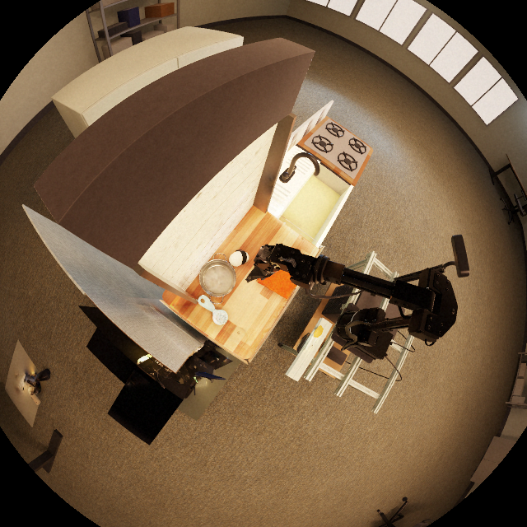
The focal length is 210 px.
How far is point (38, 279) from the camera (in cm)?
83.6
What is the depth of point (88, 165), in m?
0.091
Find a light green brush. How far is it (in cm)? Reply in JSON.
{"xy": [219, 316], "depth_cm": 52.6}
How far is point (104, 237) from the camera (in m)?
0.131
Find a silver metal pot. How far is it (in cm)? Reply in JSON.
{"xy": [214, 275], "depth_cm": 55.9}
